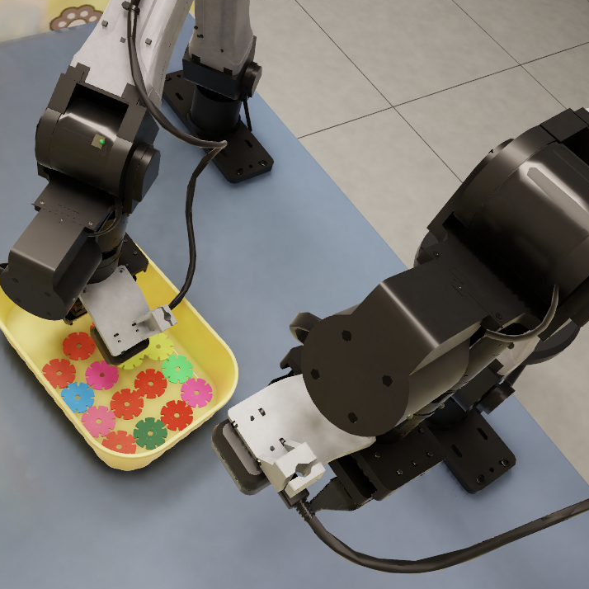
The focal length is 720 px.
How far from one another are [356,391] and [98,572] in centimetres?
41.5

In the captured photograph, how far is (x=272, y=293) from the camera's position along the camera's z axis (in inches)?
32.78

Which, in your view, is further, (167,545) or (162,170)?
(162,170)

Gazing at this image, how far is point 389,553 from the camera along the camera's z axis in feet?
2.28

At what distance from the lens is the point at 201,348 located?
2.398 feet

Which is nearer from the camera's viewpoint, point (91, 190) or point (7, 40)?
point (91, 190)

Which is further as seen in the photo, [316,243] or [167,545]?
[316,243]

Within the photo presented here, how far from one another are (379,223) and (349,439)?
1617 mm

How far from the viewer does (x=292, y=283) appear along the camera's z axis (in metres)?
0.85

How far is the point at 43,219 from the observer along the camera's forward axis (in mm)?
522

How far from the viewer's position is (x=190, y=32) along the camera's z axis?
105.7 cm

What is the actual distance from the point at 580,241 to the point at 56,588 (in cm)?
51.7

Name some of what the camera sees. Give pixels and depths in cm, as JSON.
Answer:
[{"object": "red snowflake block", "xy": [186, 419], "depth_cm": 71.5}, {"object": "pink snowflake block", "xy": [103, 416], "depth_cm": 69.5}, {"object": "yellow storage box", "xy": [15, 322], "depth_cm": 72.9}]

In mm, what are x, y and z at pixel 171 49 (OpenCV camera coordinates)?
(-94, -187, 547)

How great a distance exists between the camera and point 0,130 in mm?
869

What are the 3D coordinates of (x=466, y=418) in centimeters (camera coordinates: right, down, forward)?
(18.6, 13.4, 78.5)

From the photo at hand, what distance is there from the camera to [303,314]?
34.4 centimetres

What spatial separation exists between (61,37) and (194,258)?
0.49m
